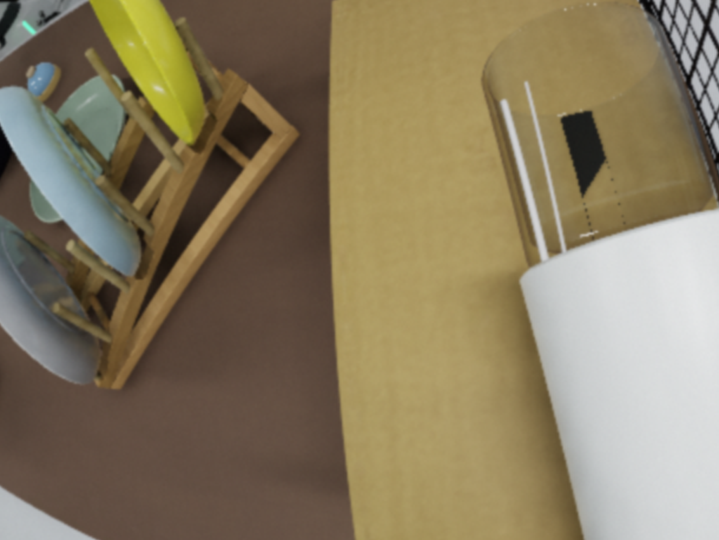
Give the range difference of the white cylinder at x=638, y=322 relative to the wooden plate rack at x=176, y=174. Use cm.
About -26.4cm.
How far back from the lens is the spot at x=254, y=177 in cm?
About 40.2cm.
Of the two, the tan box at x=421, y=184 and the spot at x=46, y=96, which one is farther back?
The spot at x=46, y=96.
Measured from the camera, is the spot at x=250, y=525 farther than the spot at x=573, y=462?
Yes.
